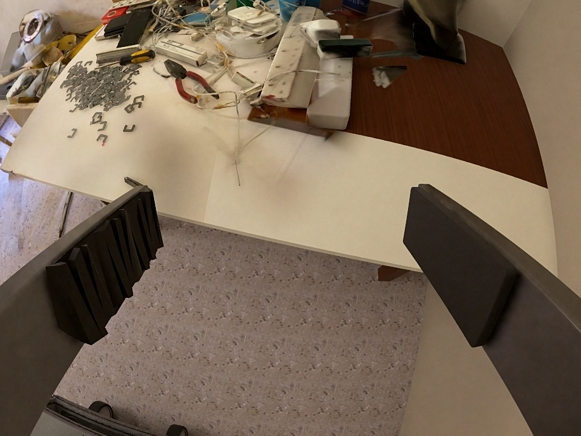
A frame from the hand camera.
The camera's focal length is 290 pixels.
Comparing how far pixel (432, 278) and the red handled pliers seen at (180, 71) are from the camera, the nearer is pixel (432, 278).
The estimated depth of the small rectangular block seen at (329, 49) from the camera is 51.3 centimetres.
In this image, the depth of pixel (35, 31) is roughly 81.3 centimetres.
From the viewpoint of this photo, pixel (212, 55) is 58.2 centimetres away.
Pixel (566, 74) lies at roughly 41.4 centimetres from the camera.
